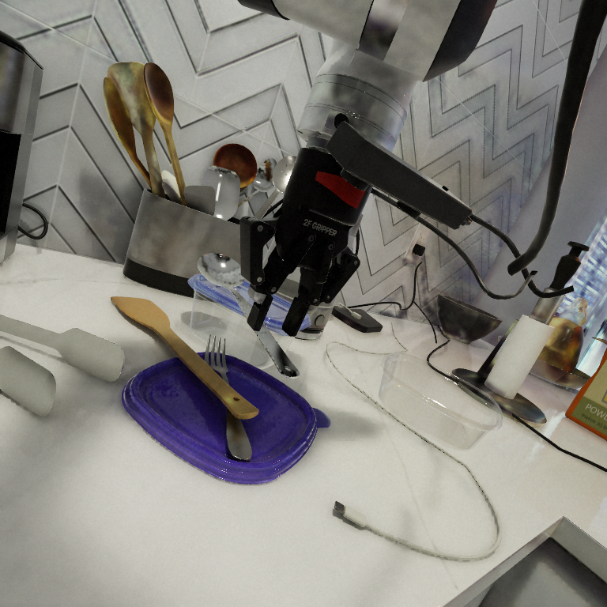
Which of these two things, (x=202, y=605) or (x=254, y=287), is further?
(x=254, y=287)

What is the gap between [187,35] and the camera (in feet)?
1.85

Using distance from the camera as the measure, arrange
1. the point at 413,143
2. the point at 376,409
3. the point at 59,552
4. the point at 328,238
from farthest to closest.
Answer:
the point at 413,143 → the point at 376,409 → the point at 328,238 → the point at 59,552

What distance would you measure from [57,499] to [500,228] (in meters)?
1.43

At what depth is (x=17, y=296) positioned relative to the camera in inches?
16.08

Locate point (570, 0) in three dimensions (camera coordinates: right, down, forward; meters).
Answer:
(0.741, -0.842, 1.006)

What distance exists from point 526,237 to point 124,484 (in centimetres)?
159.9

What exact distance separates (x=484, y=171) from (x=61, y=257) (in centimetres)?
113.1

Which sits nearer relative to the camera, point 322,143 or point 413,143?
point 322,143

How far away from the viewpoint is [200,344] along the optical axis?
18.36 inches

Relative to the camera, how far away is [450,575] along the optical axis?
10.52 inches

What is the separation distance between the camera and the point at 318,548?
0.25m

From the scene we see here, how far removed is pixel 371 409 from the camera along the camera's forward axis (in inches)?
18.74

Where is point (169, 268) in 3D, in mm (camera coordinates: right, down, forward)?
(-217, -57, 586)

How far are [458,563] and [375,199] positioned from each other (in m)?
0.79

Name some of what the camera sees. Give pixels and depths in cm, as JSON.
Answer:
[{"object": "steel ladle", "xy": [262, 179], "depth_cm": 72.2}, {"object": "clear plastic container", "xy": [458, 424], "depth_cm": 43.4}, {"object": "wooden spatula", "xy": [150, 320], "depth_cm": 45.0}, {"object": "metallic cooking spoon", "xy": [228, 276], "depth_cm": 50.9}, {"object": "paper roll", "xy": [506, 371], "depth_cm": 70.5}]

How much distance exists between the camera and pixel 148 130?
527mm

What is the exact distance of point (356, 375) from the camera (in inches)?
22.51
